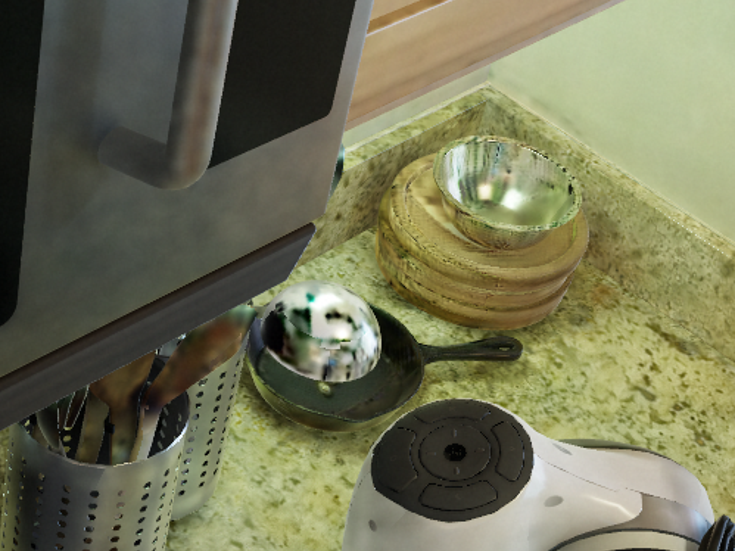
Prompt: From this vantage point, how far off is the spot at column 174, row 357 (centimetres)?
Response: 116 cm

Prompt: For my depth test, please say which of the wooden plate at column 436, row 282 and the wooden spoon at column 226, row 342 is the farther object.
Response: the wooden plate

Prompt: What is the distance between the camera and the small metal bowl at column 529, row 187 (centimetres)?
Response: 159 cm

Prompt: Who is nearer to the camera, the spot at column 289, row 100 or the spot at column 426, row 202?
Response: the spot at column 289, row 100

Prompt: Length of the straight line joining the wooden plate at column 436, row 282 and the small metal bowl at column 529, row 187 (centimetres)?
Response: 14 cm

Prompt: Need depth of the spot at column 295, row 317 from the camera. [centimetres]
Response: 118 cm

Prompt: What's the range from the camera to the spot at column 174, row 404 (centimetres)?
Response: 120 cm

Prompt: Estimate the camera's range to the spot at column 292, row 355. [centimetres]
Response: 118 cm

